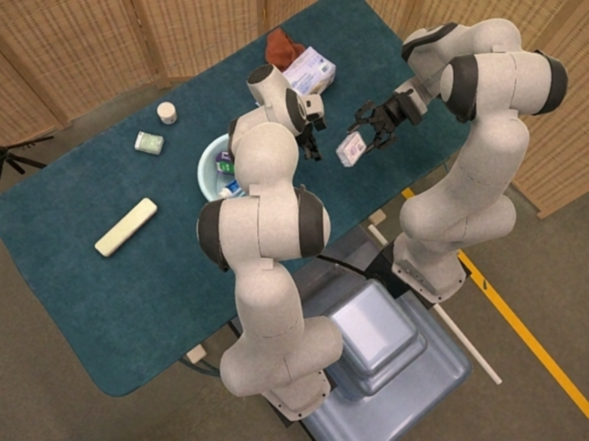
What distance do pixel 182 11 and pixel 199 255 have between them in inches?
43.77

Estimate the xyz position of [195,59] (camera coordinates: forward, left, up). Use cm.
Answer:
(229.5, 45.3, 74.1)

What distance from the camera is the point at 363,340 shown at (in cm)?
135.2

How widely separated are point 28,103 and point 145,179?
1.014m

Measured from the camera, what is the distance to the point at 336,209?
58.39 inches

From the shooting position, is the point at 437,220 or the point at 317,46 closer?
the point at 437,220

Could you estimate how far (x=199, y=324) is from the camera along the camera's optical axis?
136.4cm

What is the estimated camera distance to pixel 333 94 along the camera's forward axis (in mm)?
1603

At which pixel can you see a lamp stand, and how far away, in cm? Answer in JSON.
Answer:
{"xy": [11, 158], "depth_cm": 205.5}

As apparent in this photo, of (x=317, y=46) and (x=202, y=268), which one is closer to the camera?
(x=202, y=268)

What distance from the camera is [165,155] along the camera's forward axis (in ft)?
4.964

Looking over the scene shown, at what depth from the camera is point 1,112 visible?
2.088 m

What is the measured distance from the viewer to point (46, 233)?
1424 mm

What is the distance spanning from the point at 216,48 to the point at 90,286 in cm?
129.7

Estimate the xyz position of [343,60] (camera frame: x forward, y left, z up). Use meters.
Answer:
(1.645, -0.163, 0.529)

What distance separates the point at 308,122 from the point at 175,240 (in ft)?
1.710

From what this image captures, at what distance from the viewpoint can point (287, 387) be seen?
1219 millimetres

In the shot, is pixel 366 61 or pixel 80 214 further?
pixel 366 61
